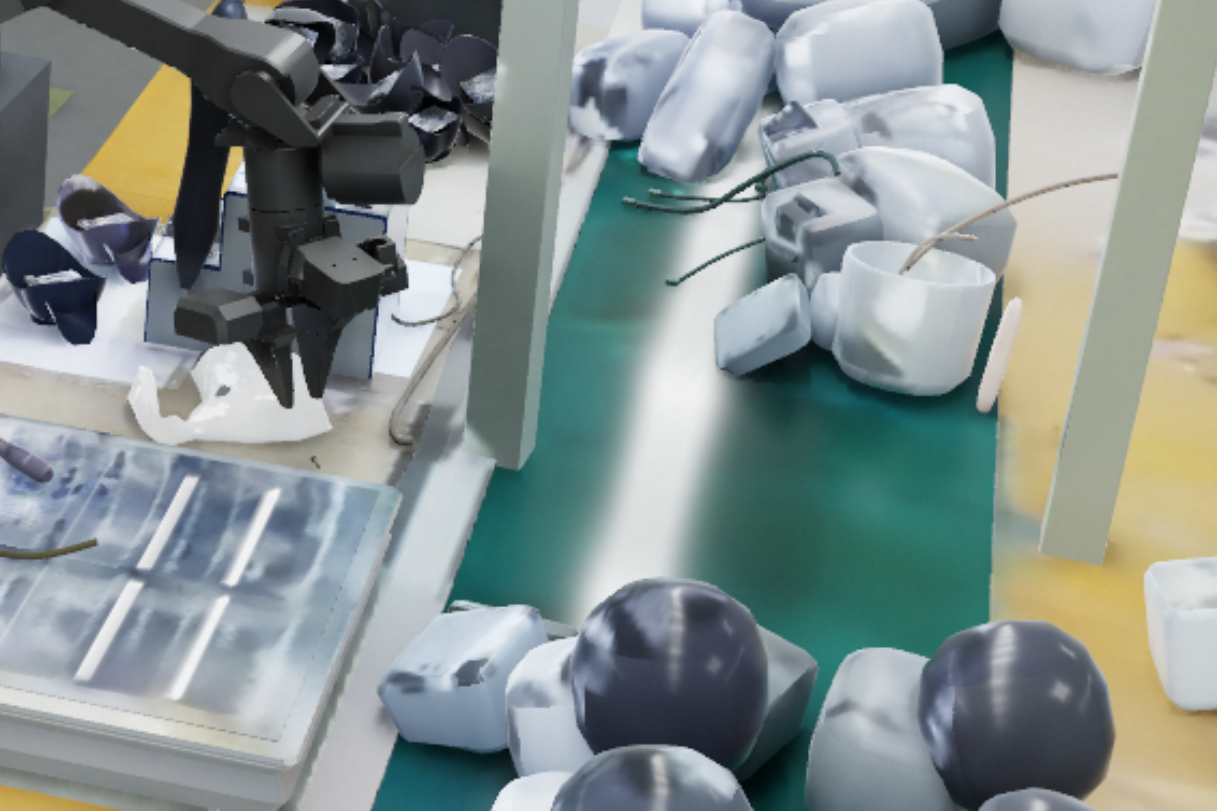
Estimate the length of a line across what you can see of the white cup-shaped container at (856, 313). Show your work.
Real size ~ 21.0 cm
Opposite edges: (739, 300), (982, 327)
Apparent size = sqrt((982 - 739)**2 + (327 - 300)**2) = 244 px
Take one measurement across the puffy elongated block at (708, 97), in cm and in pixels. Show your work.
Real size ~ 8.8 cm
Opposite edges: (671, 79), (752, 119)
Apparent size = sqrt((752 - 671)**2 + (119 - 79)**2) = 90 px
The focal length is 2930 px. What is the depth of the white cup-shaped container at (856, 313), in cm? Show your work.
Distance = focal length * real size / apparent size = 2930 * 21.0 / 244 = 252.2 cm
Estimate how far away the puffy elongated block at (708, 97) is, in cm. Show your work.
Distance = focal length * real size / apparent size = 2930 * 8.8 / 90 = 286.5 cm
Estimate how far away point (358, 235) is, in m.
2.297
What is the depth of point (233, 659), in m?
1.882
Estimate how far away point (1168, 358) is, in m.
2.532
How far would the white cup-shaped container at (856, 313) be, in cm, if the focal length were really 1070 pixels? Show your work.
Distance = focal length * real size / apparent size = 1070 * 21.0 / 244 = 92.1 cm
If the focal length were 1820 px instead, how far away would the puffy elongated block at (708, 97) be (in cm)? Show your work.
Distance = focal length * real size / apparent size = 1820 * 8.8 / 90 = 178.0 cm
